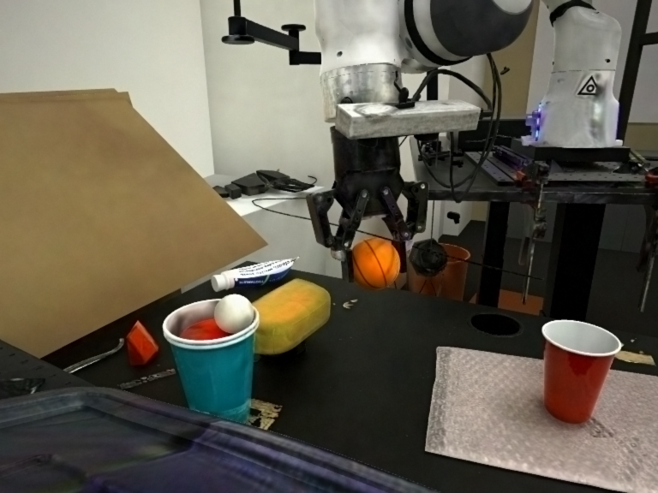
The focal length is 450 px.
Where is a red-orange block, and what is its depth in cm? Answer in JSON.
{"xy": [140, 344], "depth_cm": 60.7}
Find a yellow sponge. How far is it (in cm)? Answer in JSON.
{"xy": [302, 314], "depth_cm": 58.1}
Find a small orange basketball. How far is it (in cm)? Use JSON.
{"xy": [367, 271], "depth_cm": 49.8}
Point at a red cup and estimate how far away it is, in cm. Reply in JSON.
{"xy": [573, 393], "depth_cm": 46.6}
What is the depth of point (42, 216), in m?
0.674
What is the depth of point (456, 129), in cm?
42.8
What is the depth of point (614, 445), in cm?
45.4
